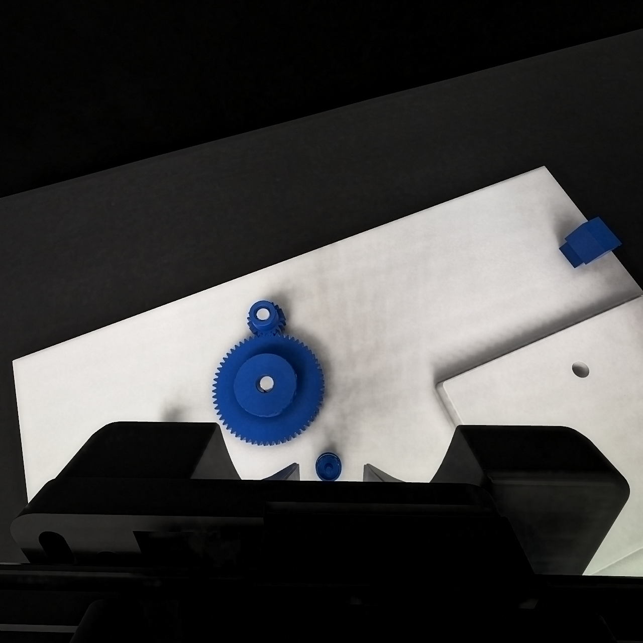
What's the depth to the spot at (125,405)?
0.196 m
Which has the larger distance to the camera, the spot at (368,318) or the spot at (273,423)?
the spot at (368,318)
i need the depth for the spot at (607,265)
0.220 m
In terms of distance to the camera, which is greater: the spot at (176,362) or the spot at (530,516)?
the spot at (176,362)
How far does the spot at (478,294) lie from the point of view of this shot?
0.215 m
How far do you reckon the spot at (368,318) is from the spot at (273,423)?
0.086 m
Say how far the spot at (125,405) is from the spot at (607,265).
0.316 m
